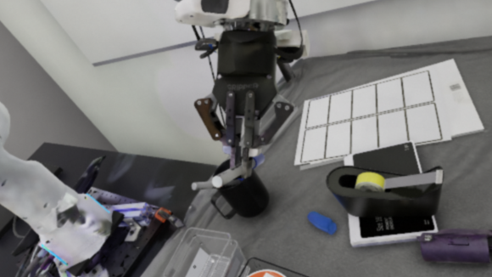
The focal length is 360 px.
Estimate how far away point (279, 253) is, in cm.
64.1
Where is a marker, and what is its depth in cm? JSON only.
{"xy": [219, 180], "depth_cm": 40.2}
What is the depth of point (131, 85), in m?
1.760
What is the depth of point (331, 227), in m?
0.616
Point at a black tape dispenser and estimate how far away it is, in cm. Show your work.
Position in the image: (420, 191)
Opposite edges: (384, 170), (384, 216)
Apparent size = 216 − 170 = 46 px
Physical size ≈ 7.1 cm
Distance = focal length × physical size ÷ apparent size = 360 × 7.1 ÷ 46 = 55.6 cm
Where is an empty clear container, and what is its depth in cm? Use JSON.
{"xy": [199, 263], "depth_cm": 66.5}
